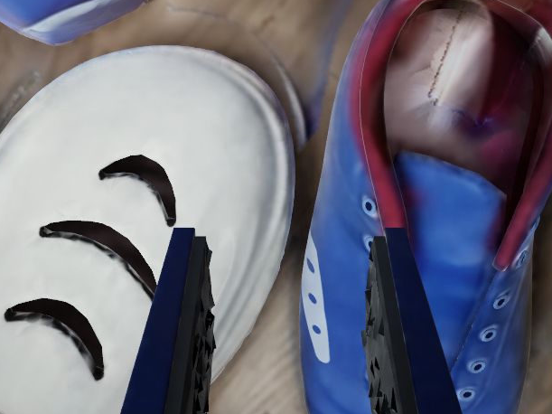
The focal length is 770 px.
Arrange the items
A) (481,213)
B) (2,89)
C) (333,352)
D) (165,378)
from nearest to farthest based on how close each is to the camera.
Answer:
(165,378) → (481,213) → (333,352) → (2,89)

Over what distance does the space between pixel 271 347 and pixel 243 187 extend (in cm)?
9.0

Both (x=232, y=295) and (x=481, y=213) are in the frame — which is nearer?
(x=481, y=213)

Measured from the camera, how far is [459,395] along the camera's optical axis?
0.29 m

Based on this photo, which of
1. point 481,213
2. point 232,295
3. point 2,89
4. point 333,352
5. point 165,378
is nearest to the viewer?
point 165,378

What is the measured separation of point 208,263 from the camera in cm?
13.4

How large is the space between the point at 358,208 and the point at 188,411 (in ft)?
0.53

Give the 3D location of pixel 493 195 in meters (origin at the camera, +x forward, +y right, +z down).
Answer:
(0.256, 0.072, -0.004)

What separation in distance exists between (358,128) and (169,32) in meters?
0.11

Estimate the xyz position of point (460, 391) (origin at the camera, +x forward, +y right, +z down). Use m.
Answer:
(0.286, 0.068, 0.068)

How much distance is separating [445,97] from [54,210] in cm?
15.7

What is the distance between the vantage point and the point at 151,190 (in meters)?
0.27

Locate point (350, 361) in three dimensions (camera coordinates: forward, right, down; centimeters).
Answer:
(29.7, 2.8, 5.9)

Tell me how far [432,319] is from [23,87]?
0.849ft

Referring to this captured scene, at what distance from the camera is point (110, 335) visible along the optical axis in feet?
0.84

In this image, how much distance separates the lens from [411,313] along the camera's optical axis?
0.380 feet

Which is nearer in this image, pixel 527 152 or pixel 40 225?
pixel 40 225

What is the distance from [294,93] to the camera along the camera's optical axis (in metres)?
0.32

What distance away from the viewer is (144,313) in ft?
0.86

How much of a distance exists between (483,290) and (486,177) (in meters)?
0.07

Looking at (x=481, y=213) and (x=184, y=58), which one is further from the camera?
(x=184, y=58)

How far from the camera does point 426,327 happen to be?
0.371 ft

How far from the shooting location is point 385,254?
0.423 ft
